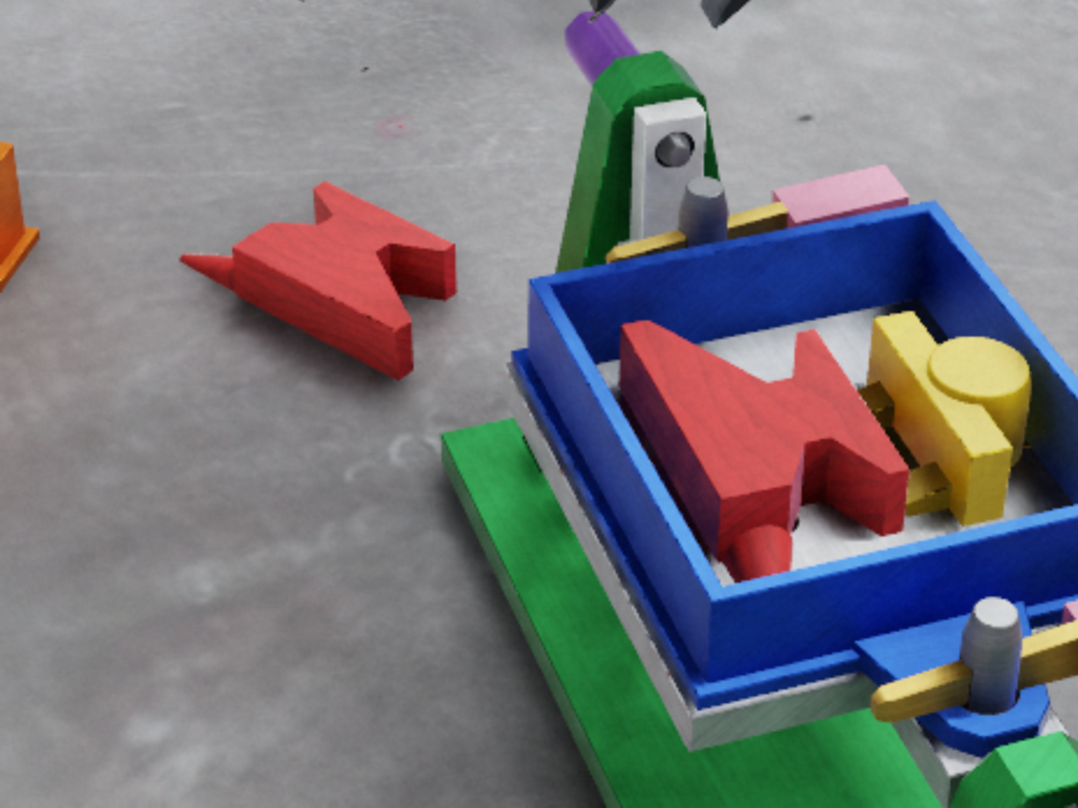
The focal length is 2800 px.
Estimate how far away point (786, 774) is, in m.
0.651
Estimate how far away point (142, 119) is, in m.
0.900
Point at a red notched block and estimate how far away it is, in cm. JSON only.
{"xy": [356, 314], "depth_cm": 78.7}
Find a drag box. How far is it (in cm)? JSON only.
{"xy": [742, 660], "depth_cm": 56.0}
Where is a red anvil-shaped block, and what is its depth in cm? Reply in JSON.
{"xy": [763, 465], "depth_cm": 59.6}
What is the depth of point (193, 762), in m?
0.669
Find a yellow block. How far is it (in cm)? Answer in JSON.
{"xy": [946, 388], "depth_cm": 61.3}
